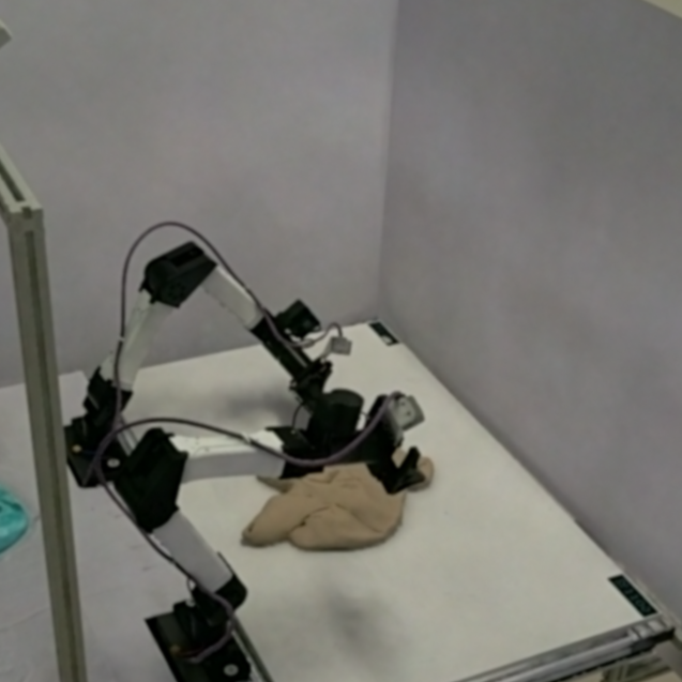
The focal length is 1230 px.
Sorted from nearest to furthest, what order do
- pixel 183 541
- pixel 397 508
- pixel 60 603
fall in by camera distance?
pixel 60 603
pixel 183 541
pixel 397 508

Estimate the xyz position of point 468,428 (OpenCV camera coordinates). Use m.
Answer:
(0.274, 0.191, 2.645)

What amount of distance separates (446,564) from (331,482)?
279 millimetres

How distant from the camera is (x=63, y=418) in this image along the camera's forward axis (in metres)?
2.587

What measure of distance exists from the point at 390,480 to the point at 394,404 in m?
0.137

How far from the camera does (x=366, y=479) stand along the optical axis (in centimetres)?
239.0

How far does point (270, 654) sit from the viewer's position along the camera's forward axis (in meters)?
2.038

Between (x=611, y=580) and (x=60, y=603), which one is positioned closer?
(x=60, y=603)

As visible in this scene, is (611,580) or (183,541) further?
(611,580)

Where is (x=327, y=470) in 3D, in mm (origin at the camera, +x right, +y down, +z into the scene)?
(-27, 257, 2409)

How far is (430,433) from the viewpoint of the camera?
2623 millimetres

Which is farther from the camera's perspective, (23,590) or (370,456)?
(23,590)

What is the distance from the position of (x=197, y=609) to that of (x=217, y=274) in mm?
708

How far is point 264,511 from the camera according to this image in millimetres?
2308

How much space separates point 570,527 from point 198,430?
79.4 cm

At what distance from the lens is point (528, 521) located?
238.2 cm

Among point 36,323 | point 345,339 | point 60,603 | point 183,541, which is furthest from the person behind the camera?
point 345,339

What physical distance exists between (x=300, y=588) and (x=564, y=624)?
473mm

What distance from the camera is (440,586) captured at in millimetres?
2209

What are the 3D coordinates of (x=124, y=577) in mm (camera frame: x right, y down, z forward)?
(-389, 426, 2174)

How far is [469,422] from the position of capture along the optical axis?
2666 millimetres

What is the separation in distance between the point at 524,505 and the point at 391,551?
1.020 feet

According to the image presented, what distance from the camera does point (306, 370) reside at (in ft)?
8.403
